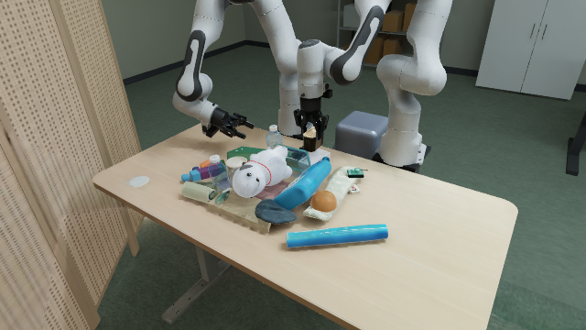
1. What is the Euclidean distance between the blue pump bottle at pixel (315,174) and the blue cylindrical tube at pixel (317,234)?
0.22 m
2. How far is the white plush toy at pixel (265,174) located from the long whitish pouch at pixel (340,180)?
0.28 m
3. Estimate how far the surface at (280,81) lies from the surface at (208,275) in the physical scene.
1.02 m
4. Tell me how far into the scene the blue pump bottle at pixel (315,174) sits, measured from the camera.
1.19 m
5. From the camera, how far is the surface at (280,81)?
1.58 m
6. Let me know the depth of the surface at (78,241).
1.58 m
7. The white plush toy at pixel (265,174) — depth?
1.20 m
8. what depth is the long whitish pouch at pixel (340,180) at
1.30 m
